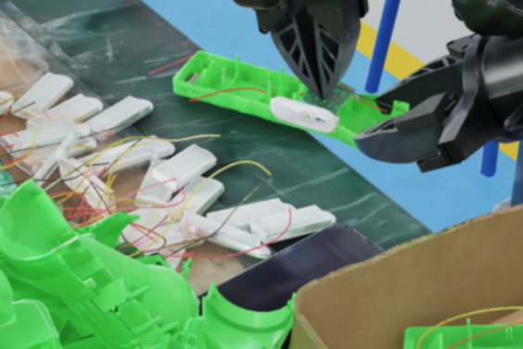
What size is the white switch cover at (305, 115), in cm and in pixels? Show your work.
True span ~ 5.0 cm
Edges: (269, 105), (336, 124)
Span in pixels = sqrt((336 - 269)**2 + (124 - 105)**2) = 70 px
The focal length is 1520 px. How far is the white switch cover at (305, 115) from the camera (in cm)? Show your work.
Distance from the camera = focal length * true span / span in pixels = 1520 * 5.0 / 70 = 108.6 cm
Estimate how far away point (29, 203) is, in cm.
70.5
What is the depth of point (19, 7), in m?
1.179
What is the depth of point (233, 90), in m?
1.078
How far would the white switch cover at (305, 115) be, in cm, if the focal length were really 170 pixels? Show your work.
Distance from the camera = focal length * true span / span in pixels = 170 * 5.0 / 70 = 12.1 cm
